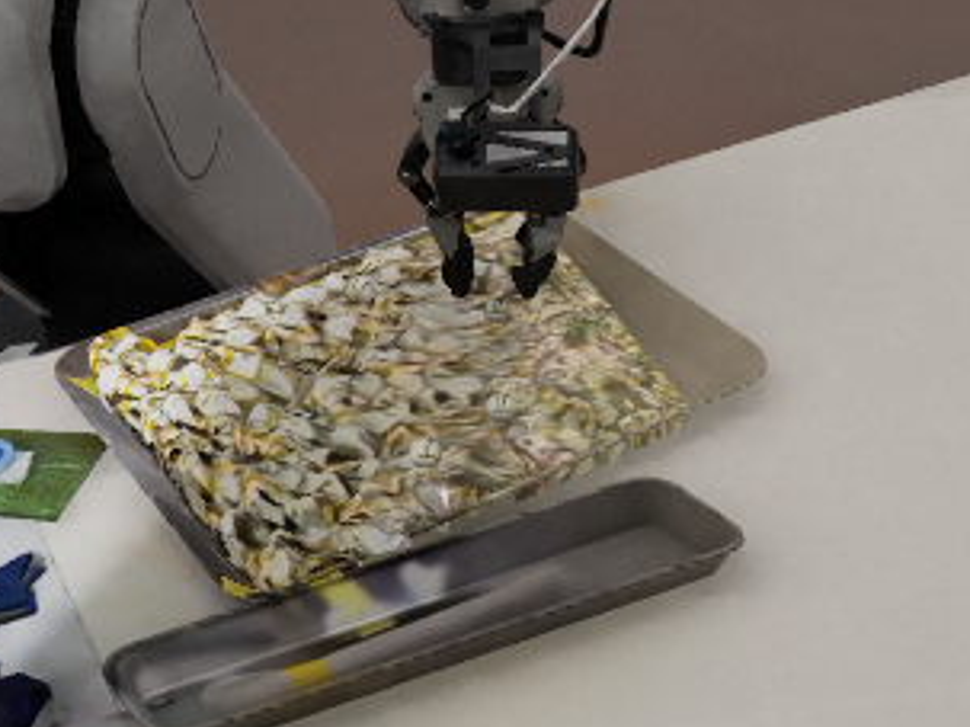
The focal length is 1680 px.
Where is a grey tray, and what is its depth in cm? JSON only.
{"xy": [244, 667], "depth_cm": 71.5}
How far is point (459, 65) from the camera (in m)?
0.859
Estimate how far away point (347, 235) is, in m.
2.511
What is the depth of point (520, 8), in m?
0.844
